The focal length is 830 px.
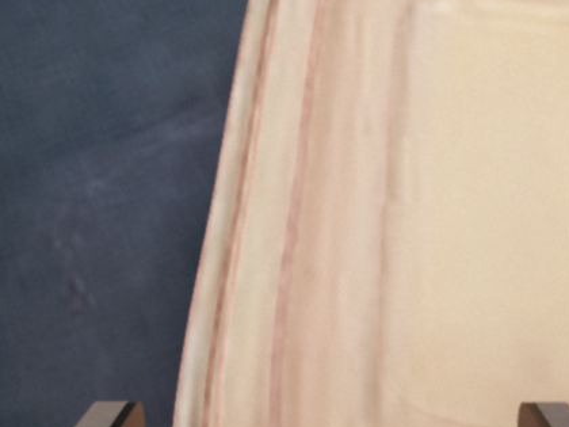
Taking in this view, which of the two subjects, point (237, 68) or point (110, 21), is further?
point (110, 21)

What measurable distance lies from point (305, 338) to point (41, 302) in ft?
0.32

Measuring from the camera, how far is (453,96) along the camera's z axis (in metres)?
0.19

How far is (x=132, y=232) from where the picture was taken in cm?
24.4

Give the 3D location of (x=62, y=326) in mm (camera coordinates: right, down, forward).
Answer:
(-61, 31, 233)

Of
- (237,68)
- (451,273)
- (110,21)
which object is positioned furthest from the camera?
(110,21)

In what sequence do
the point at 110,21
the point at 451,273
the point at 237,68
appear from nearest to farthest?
the point at 451,273 < the point at 237,68 < the point at 110,21

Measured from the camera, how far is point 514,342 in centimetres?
16.7

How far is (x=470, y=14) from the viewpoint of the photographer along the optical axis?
0.660ft

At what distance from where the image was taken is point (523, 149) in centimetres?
18.5

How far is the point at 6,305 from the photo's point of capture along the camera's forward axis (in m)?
0.24

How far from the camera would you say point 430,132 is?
0.617ft

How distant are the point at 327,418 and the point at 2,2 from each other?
0.19m

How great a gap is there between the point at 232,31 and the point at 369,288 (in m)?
0.13

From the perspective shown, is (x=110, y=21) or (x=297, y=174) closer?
(x=297, y=174)

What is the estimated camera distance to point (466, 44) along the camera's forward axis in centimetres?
19.8

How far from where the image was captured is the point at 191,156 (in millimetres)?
253

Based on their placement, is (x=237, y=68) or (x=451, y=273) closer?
(x=451, y=273)

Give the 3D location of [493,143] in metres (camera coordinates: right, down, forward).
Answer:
(0.048, -0.016, 0.186)

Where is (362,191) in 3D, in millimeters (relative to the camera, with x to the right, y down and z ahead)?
(17, -5, 184)

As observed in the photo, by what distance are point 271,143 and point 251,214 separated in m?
0.02
